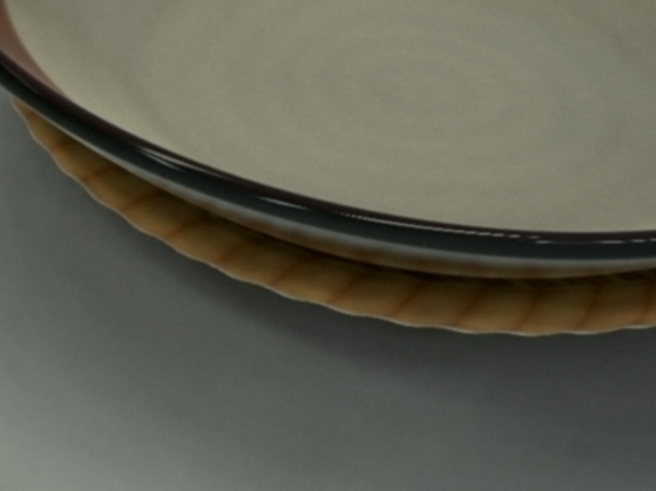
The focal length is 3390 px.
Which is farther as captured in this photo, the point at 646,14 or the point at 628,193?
the point at 646,14

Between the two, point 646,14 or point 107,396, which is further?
point 646,14

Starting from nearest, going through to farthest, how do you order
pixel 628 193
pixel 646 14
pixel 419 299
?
pixel 419 299
pixel 628 193
pixel 646 14

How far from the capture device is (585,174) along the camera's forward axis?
0.623m

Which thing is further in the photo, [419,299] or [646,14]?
[646,14]

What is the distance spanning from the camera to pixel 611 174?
62.5cm

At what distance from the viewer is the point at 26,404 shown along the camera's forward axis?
0.588 m

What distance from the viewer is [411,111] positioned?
2.082 ft

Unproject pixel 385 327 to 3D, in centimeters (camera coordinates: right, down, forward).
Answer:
(1.0, 1.5, 61.6)

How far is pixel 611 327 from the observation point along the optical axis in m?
0.585

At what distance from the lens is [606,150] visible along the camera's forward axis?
0.632 m

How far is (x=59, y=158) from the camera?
60.9 centimetres

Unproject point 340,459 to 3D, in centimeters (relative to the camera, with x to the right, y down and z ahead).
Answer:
(0.2, 3.7, 58.4)

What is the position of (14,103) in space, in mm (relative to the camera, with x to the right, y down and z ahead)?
(-58, -26, 622)

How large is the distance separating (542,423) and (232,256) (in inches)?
2.47

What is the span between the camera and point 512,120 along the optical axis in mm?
637

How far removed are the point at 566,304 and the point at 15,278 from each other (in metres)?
0.104

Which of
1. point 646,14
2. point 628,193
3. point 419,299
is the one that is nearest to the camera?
point 419,299

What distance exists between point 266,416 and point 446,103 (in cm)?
8.1

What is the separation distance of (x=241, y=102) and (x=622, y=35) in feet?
0.283

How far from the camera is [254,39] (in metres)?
0.651

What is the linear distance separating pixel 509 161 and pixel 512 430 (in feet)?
0.183

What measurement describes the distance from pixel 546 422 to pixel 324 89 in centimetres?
8.2
